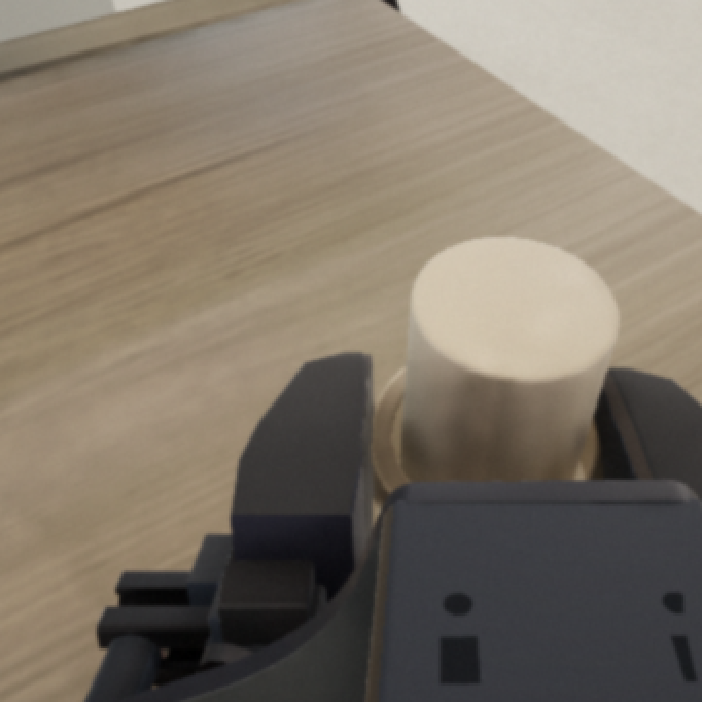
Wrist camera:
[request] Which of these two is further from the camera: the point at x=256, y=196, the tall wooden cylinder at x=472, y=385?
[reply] point at x=256, y=196
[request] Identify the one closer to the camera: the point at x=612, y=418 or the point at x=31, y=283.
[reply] point at x=612, y=418
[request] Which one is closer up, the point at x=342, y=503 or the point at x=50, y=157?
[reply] point at x=342, y=503
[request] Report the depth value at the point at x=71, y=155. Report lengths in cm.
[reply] 31.4
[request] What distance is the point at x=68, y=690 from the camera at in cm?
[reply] 18.1
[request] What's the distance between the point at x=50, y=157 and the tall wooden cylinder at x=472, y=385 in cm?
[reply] 24.9
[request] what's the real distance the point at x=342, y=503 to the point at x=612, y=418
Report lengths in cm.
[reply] 4.6
